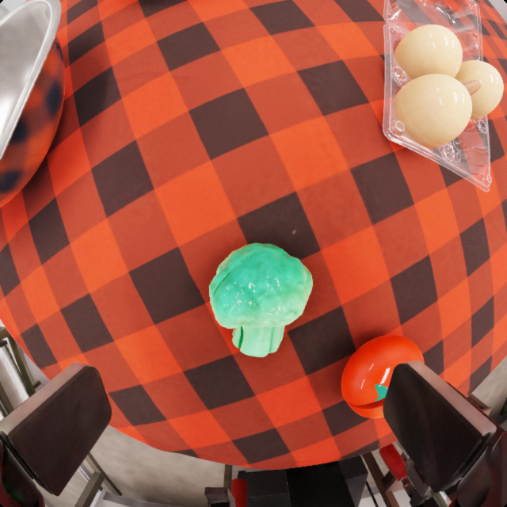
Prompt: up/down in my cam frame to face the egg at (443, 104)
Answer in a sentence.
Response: In the camera picture, the vertical way to aim at the egg at (443, 104) is up.

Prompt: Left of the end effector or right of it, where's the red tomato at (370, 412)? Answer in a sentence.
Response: Aligning the TCP with the red tomato at (370, 412) requires a shift to the right.

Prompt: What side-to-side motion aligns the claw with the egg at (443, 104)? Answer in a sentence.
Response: The TCP must translate sideways to align with the egg at (443, 104), by 100mm right.

